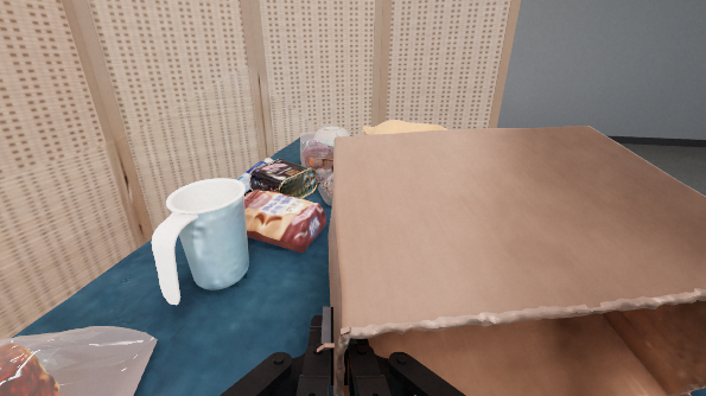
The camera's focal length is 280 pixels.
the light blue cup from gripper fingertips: 16.9 cm
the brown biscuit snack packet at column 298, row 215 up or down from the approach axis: up
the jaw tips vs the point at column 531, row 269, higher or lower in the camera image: lower
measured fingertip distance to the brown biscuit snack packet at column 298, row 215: 20.6 cm
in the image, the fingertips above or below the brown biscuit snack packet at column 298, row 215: below
